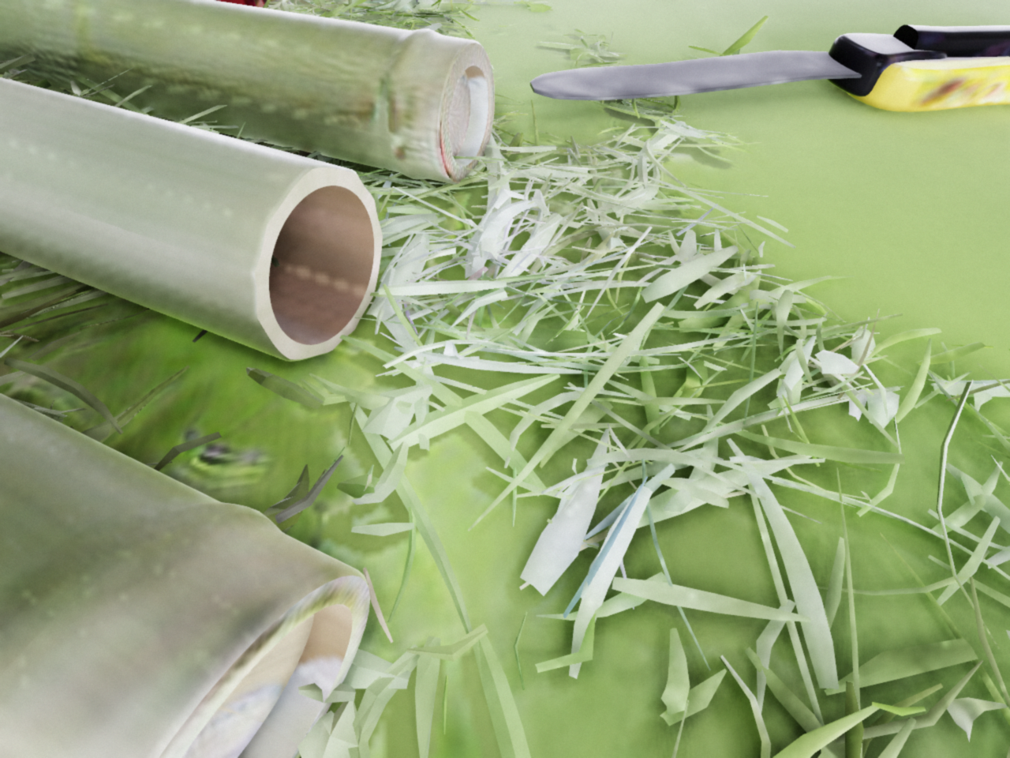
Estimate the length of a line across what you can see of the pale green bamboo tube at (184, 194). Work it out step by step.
True span ≈ 3.2 cm
Edges: (154, 310), (202, 129)
Span in the image = sqrt((202 - 154)^2 + (310 - 129)^2) = 187 px
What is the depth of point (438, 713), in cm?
6.4
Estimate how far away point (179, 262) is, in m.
0.080
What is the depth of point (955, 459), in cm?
8.8
